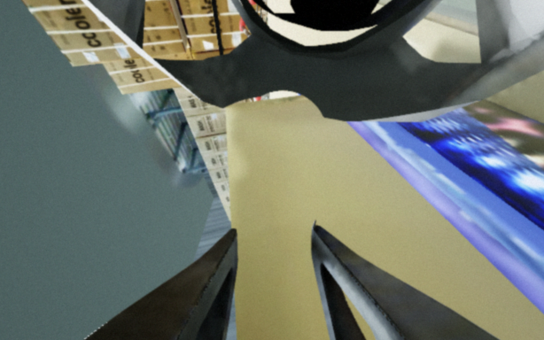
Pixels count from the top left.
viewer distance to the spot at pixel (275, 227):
0.111 m.
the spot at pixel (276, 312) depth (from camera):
0.085 m.
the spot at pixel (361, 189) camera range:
0.128 m.
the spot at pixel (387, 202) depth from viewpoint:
0.120 m.
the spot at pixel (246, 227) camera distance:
0.112 m.
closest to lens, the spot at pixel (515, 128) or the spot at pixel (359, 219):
The spot at pixel (359, 219).
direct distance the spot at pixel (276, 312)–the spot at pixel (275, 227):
0.039 m.
